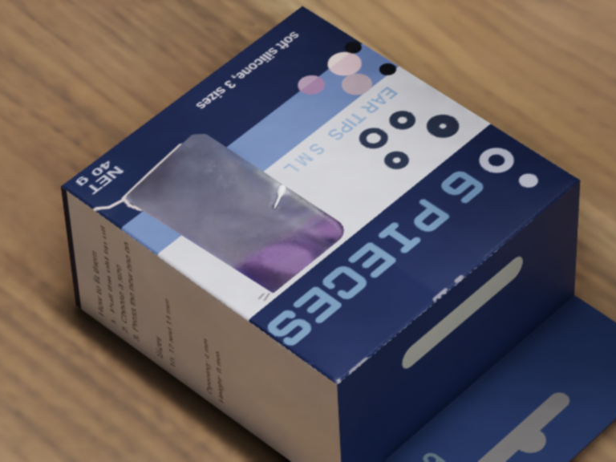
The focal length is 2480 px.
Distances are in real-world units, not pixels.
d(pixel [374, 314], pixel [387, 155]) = 4.6 centimeters
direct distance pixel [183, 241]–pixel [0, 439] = 6.2 centimeters
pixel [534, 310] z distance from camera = 55.9 centimeters
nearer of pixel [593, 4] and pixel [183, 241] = Pixel [183, 241]
